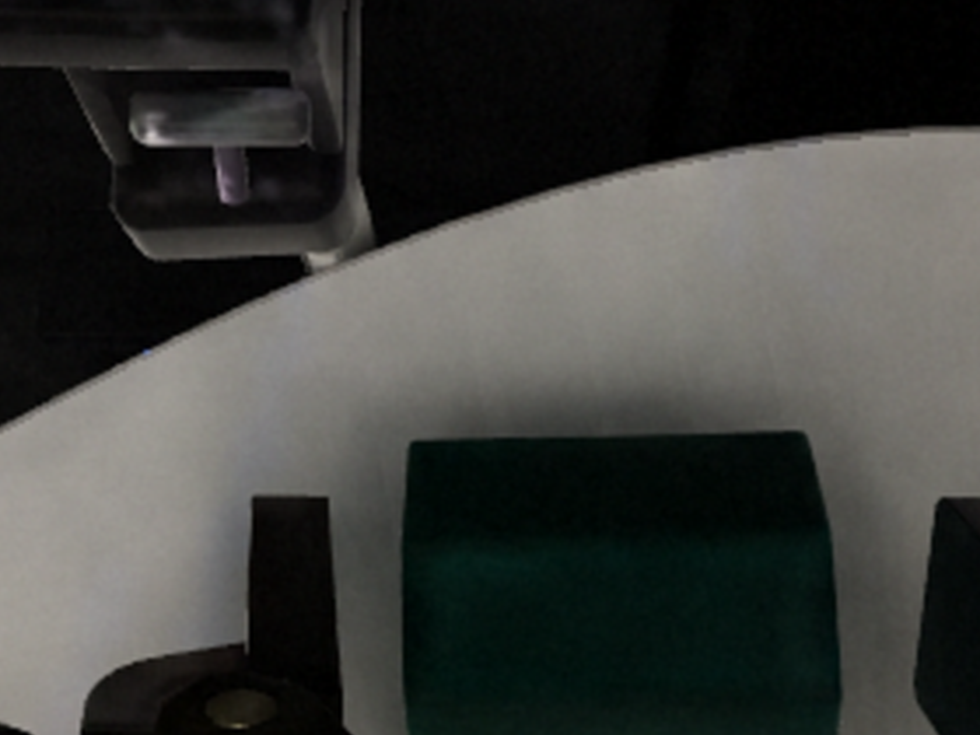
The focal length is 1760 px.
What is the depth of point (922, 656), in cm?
16.6
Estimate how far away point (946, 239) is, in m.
0.204
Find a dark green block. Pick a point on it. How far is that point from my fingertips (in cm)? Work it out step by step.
Where the fingertips would meet: at (616, 575), depth ~ 17.0 cm
Dark green block: at (586, 554), depth ~ 16.5 cm
Forward = object depth - fingertip depth = 16.5 - 17.0 = -0.5 cm
Right of the fingertips ~ -0.4 cm
Down from the fingertips ~ -0.3 cm
Total distance = sqrt(forward**2 + right**2 + down**2) = sqrt((-0.5)**2 + (-0.4)**2 + (-0.3)**2) = 0.7 cm
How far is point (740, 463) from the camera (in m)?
0.172
